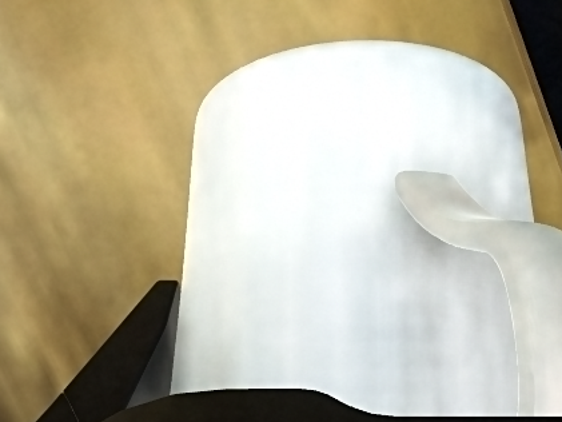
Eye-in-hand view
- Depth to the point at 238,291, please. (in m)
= 0.109
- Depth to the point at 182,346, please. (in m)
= 0.118
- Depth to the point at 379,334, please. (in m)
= 0.099
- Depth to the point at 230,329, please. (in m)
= 0.107
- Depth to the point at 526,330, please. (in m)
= 0.071
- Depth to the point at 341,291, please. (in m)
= 0.102
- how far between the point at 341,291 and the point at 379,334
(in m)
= 0.008
